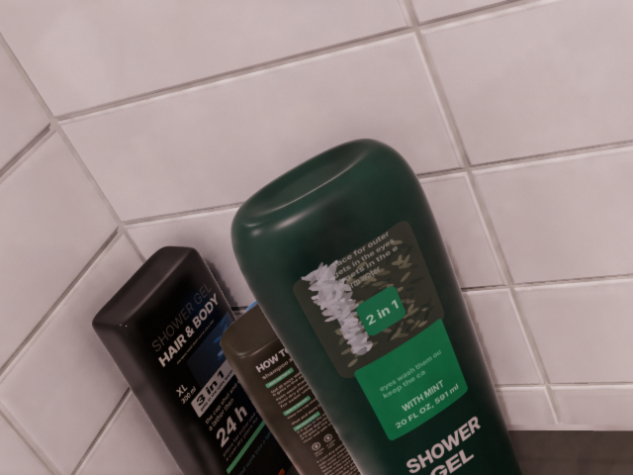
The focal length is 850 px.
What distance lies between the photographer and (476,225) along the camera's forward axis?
0.417 metres

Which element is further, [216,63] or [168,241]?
[168,241]

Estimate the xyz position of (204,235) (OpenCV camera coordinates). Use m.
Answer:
(-0.065, -0.001, 0.492)

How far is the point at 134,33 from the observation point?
0.417 metres

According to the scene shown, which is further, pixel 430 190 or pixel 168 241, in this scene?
pixel 168 241

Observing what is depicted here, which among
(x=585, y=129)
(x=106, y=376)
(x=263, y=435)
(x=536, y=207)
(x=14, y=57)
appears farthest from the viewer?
(x=263, y=435)

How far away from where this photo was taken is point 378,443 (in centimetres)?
39.2

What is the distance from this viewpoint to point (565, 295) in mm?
425

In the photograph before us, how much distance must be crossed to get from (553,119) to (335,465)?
22.4cm

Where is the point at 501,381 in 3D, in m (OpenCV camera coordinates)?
(0.106, 0.082, 0.482)

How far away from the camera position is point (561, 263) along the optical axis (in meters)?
0.414

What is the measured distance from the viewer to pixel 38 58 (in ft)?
1.479

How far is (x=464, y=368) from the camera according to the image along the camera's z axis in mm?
393

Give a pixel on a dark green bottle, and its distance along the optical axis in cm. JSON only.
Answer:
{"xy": [338, 264], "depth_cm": 34.5}

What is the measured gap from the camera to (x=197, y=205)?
47.9cm

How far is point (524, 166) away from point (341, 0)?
4.40 inches

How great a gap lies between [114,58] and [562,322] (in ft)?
0.877

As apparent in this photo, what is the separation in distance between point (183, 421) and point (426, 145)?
209 mm
